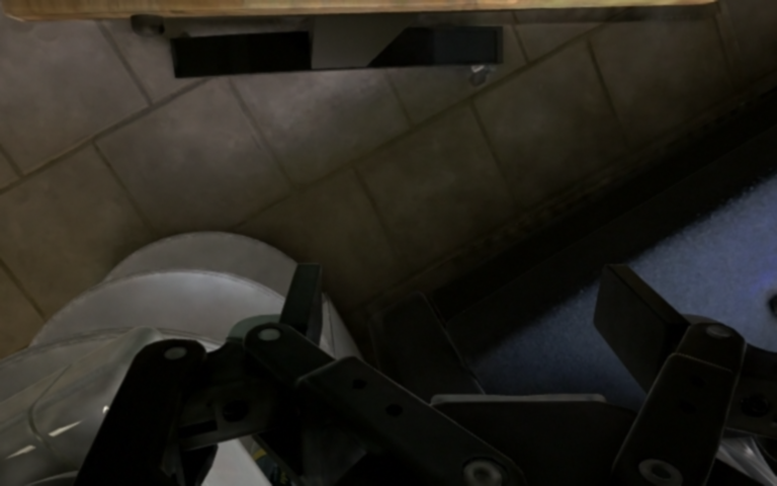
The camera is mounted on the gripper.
Operator: Work out where to send the fingers, relative to themselves, to reach point (79, 363).
(A) left: 20.1 centimeters, down: 10.7 centimeters, forward: 11.6 centimeters (B) right: 20.1 centimeters, down: 10.7 centimeters, forward: 11.6 centimeters (C) left: 20.1 centimeters, up: 10.7 centimeters, forward: 11.6 centimeters (D) right: 20.1 centimeters, up: 10.7 centimeters, forward: 11.6 centimeters
Robot: A
Operator: my fingertips and point (64, 4), less than 20 centimeters apart?
(A) Yes (B) No
Robot: B
Operator: How far should you strafe to line up with point (73, 464)?
(A) right: 18.9 centimeters (B) left: 18.9 centimeters
Robot: B
